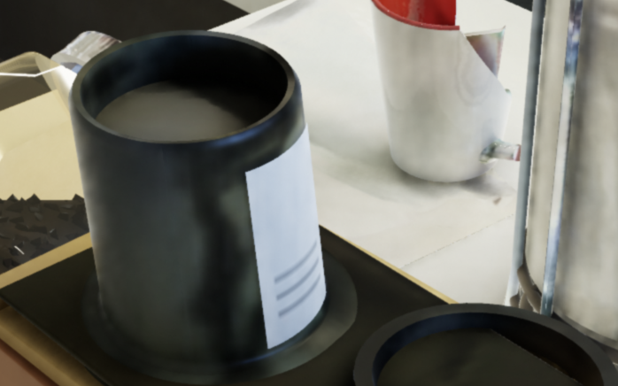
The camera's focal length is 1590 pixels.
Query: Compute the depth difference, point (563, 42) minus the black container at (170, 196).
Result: It's 0.259 m deeper.
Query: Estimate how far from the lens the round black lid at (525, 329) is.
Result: Close to 0.468 m.
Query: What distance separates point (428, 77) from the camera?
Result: Maybe 0.857 m.
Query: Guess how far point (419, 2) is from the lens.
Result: Around 0.913 m.
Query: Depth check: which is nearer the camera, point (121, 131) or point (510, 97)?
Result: Point (121, 131) is nearer.
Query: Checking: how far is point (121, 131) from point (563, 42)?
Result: Roughly 0.286 m.
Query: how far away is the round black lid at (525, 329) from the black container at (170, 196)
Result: 0.117 m
